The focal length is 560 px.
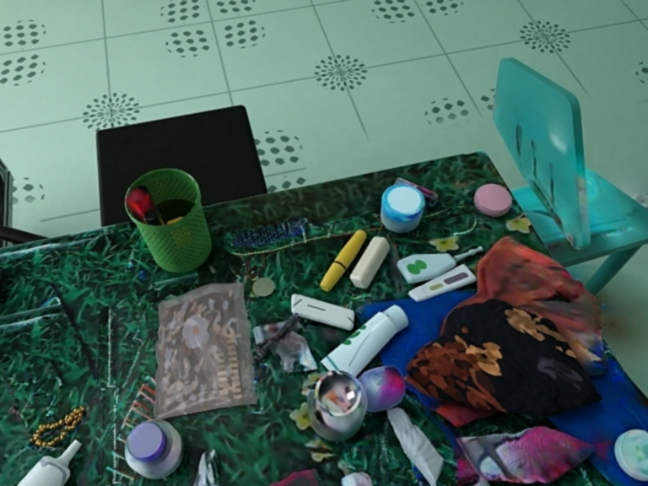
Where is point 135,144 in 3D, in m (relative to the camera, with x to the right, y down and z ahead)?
(-0.399, -0.208, 1.177)

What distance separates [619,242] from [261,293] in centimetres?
76.3

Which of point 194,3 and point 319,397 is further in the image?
point 194,3

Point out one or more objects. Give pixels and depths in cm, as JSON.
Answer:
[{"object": "patterned packet", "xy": [195, 355], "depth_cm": 62.5}, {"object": "shiny rounded jar", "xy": [328, 406], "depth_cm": 53.7}, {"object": "green basket container", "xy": [167, 212], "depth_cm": 69.7}, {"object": "crumpled pink packet", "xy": [520, 452], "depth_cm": 55.2}, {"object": "dark patterned cloth", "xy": [527, 348], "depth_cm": 59.5}, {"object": "teal plastic chair", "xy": [552, 115], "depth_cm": 74.3}]

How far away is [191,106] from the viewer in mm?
1885

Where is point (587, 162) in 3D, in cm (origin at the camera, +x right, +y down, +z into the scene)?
(83.4, -25.5, 176.1)

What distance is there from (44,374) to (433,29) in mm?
1915

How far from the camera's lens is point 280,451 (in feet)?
1.890

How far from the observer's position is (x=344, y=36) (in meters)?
2.088

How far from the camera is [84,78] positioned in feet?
6.418

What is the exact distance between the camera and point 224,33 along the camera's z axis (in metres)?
2.095

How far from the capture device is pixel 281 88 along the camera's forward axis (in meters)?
1.936

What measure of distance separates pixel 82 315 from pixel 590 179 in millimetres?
1002

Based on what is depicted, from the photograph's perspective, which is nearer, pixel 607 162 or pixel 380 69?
pixel 607 162

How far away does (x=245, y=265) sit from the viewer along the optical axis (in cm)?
69.6

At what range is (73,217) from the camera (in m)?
1.636

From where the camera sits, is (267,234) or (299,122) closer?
(267,234)

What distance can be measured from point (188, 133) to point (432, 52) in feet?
3.889
